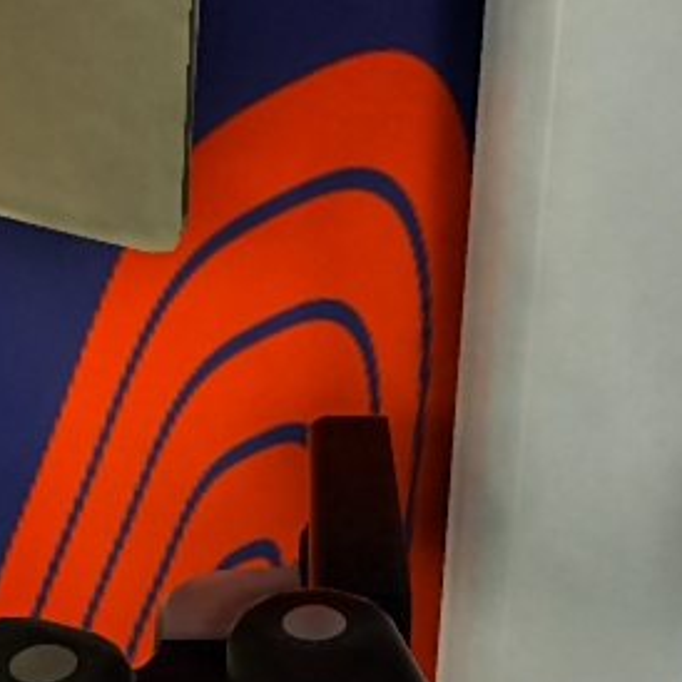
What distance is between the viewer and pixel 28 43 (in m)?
0.133

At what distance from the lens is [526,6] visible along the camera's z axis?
5.89 inches

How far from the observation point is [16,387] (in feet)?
0.557

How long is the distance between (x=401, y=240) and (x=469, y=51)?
1.8 centimetres

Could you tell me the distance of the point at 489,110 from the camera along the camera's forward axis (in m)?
0.159

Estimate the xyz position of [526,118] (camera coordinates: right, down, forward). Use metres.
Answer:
(0.016, -0.019, 0.152)

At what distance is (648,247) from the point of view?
15.6cm

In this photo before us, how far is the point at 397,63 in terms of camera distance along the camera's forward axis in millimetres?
161

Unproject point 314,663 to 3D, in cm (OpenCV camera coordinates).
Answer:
(-0.2, 2.1, 11.8)

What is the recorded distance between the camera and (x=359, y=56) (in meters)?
0.161

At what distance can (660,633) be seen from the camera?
0.562ft

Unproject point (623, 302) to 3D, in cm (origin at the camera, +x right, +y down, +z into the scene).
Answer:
(2.5, -0.3, 15.8)

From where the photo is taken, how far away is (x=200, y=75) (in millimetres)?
160
